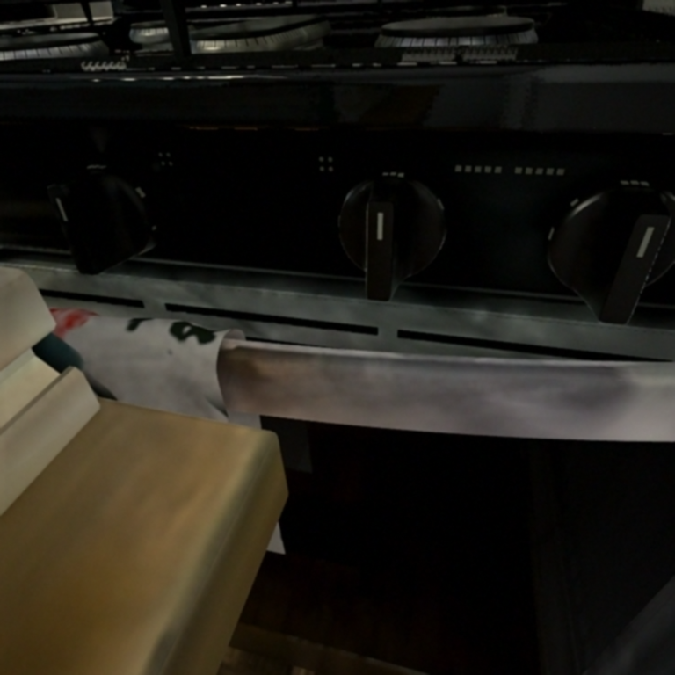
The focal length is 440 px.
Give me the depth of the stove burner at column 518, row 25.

27.4 cm.

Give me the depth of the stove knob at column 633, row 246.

16.1 cm.

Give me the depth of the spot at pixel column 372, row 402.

22.1 cm.

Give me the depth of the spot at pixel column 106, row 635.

6.8 cm.

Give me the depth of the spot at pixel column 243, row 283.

26.7 cm.

